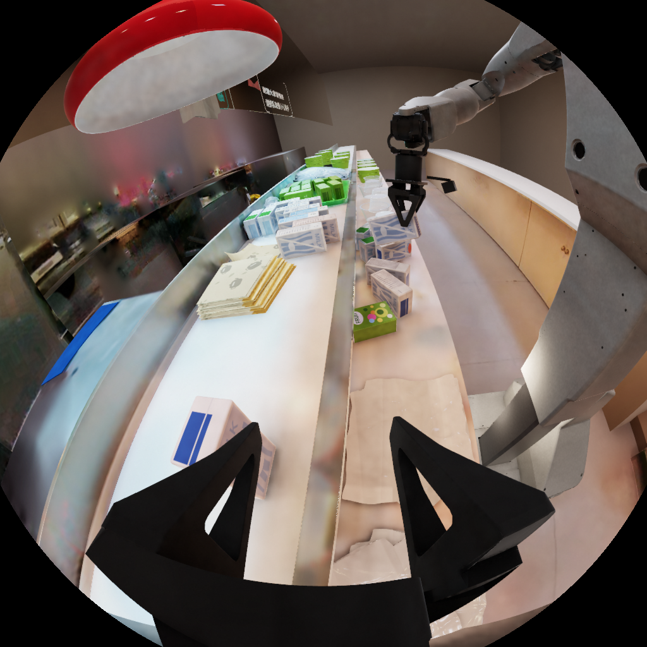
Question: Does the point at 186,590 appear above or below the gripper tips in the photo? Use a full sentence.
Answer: The point at 186,590 appears below the gripper tips in the photo.

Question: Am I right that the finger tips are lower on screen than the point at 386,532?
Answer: Nope.

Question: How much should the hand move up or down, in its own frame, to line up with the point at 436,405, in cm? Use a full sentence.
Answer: The TCP, moving up or down in the gripper's frame to center on the point at 436,405, needs to go 16 centimeters down.

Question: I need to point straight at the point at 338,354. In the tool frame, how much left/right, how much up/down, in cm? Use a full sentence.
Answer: Aligning the claw with the point at 338,354 in the gripper frame takes 2 centimeters right and 7 centimeters down.

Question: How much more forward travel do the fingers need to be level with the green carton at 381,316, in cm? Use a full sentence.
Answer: The forward offset of the green carton at 381,316 from the gripper's fingertips along the tool axis is 38 centimeters.

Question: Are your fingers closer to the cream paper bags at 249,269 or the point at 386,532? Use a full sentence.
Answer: Of the cream paper bags at 249,269 and the point at 386,532, the manipulator's fingertips sit nearer to the point at 386,532.

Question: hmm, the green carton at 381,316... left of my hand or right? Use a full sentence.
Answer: In this image, the green carton at 381,316 sits on the gripper's right.

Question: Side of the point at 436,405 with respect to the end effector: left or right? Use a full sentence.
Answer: Compared with the jaws, the point at 436,405 is off to the right.

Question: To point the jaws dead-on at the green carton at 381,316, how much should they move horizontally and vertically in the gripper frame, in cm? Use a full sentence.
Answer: In the tool frame, pointing the fingers straight at the green carton at 381,316 calls for a shift of 12 centimeters right and 7 centimeters down.

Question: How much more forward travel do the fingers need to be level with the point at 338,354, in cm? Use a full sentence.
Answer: Ignoring sideways offset, the point at 338,354 is ahead of the fingertips along the gripper's pointing direction by 21 centimeters.

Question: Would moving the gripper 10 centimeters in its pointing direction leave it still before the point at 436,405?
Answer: yep

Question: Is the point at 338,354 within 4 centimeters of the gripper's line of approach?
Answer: nope

